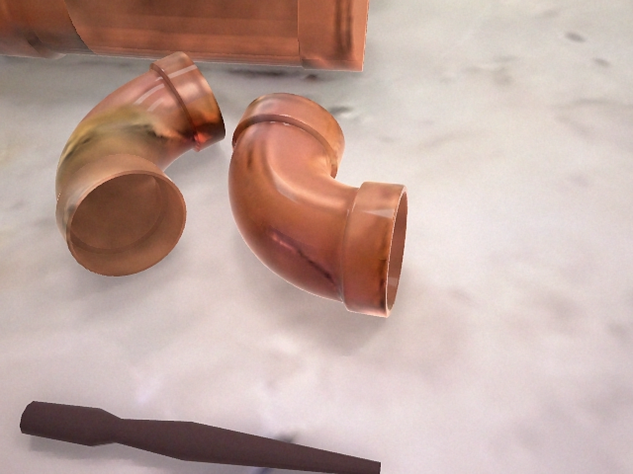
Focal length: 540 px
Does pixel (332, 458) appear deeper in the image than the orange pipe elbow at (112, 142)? no
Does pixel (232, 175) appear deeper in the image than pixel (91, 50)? no
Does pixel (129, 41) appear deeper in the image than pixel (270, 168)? yes
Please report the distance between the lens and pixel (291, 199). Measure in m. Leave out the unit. 0.259
